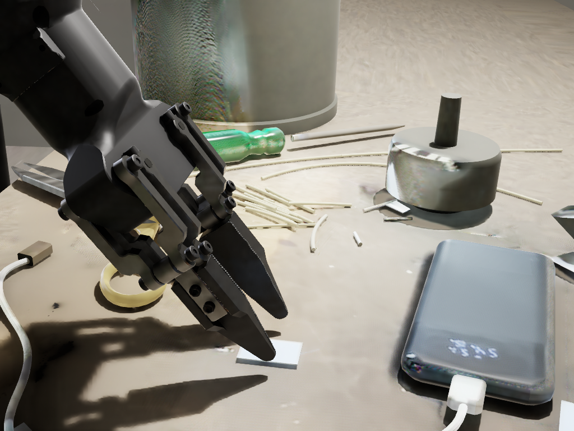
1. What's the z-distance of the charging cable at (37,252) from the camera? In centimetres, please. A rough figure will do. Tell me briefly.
The charging cable at (37,252) is at a depth of 45 centimeters.
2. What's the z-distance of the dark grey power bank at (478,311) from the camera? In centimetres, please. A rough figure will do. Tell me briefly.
The dark grey power bank at (478,311) is at a depth of 40 centimeters.
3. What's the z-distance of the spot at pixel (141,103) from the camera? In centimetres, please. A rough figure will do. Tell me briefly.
The spot at pixel (141,103) is at a depth of 35 centimeters.
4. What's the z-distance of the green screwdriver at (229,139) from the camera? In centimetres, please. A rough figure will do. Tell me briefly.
The green screwdriver at (229,139) is at a depth of 60 centimeters.
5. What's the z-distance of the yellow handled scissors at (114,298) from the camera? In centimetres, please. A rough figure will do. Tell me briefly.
The yellow handled scissors at (114,298) is at a depth of 41 centimeters.
